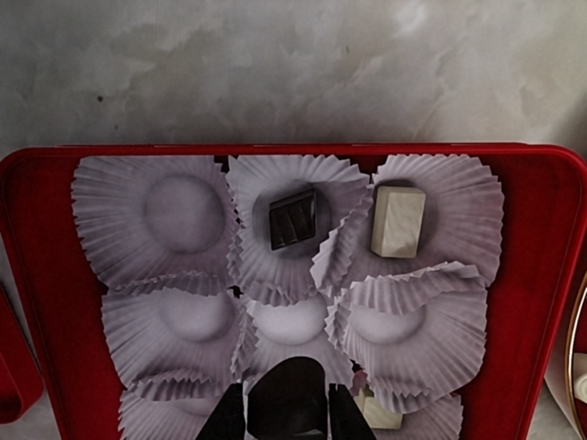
1. how about the dark chocolate at 284,409, is it farther than 9.4 cm from the camera
No.
2. how about the white chocolate block at 392,204, is it farther than 8 cm from the camera
Yes.
3. how about the surface at 559,215, is it farther than 6 cm from the camera
Yes.
4. how about the surface at 505,50, is it farther than 8.3 cm from the camera
Yes.
5. how about the surface at 72,403, is it farther than 17 cm from the camera
No.
6. how about the surface at 400,128, is it farther than 20 cm from the camera
No.
